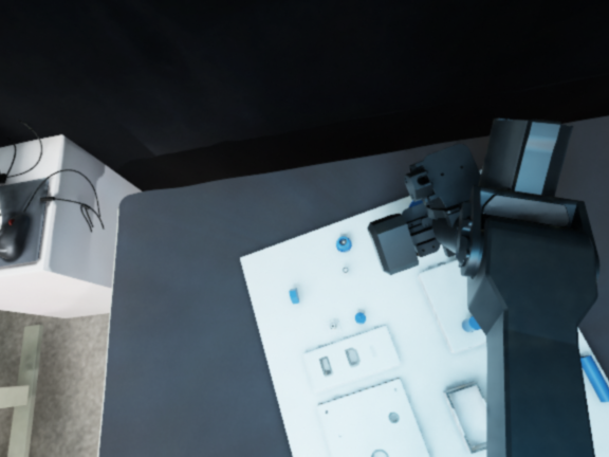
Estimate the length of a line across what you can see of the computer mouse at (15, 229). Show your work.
Real size ≈ 11.1 cm
Edges: (1, 256), (24, 214)
Size in the image = √((24 - 1)² + (256 - 214)²) = 48 px
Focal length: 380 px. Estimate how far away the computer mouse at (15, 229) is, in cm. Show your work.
Distance from the camera = focal length × real size / size in the image = 380 × 11.1 / 48 = 87.9 cm
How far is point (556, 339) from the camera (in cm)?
21.4
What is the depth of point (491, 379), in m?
0.226
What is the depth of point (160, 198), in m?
0.646
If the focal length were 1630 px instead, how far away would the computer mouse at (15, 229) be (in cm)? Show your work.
Distance from the camera = focal length × real size / size in the image = 1630 × 11.1 / 48 = 376.9 cm
